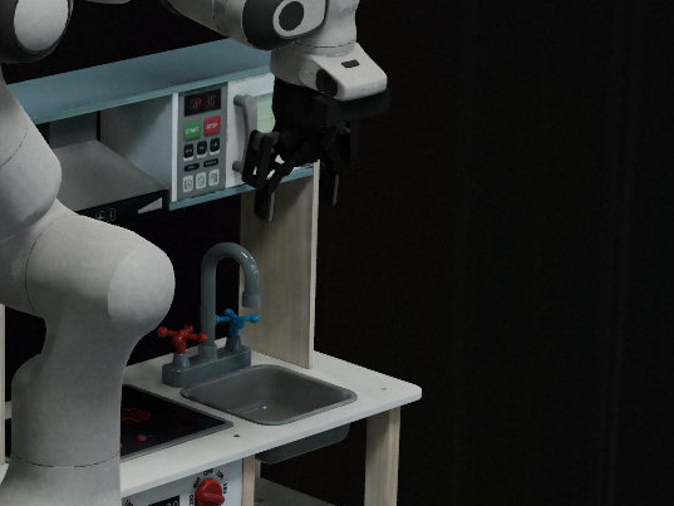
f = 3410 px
The distance from the camera to the sink basin @ (286, 398) is 4.17 metres.
The spot at pixel (369, 392) appears at a camera distance of 4.11 metres.
The range from the camera to the spot at pixel (288, 78) is 3.59 metres.
From the lens, the spot at pixel (314, 8) is about 3.51 metres away.
From the lens, the spot at pixel (305, 291) is about 4.16 metres away.
From the viewpoint of this photo, the spot at pixel (5, 463) is 3.84 metres away.
The depth of the spot at pixel (171, 92) is 3.90 metres.
The spot at pixel (37, 456) appears at a camera distance of 3.43 metres.
